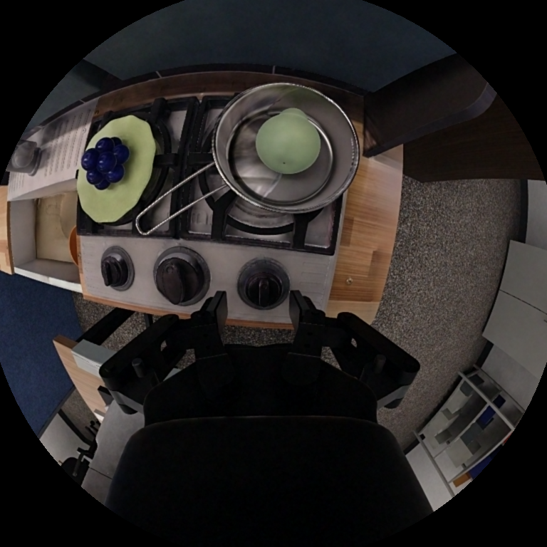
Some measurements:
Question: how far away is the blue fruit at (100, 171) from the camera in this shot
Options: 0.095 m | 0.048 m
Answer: 0.095 m

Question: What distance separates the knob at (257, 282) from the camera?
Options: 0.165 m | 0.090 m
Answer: 0.165 m

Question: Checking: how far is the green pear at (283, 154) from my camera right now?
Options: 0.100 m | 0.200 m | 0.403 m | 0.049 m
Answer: 0.100 m

